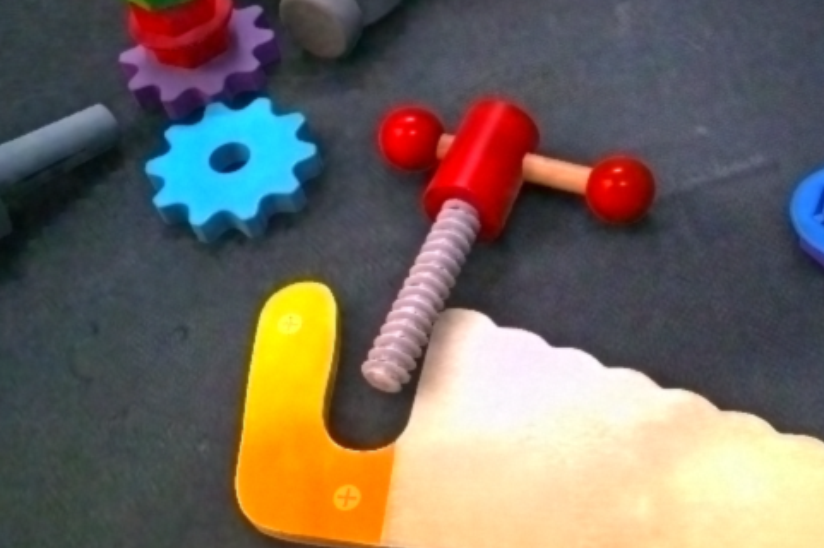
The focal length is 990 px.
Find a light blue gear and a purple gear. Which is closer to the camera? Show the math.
Light blue gear: at (235, 202), depth ≈ 29.8 cm
Purple gear: at (259, 48), depth ≈ 33.8 cm
Compare the depths: 29.8 < 33.8
Answer: light blue gear
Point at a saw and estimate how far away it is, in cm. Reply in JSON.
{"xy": [595, 471], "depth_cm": 24.2}
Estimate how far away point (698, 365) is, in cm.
26.3
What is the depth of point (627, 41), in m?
0.34
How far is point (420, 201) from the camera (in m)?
0.30
